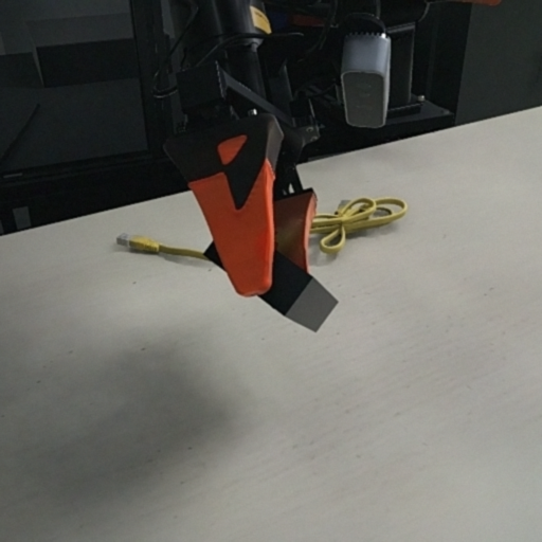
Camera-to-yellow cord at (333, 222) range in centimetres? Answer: 54.4
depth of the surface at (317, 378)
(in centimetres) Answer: 40.0
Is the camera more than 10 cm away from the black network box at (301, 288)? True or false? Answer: true
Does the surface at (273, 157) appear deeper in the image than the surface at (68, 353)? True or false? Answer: false
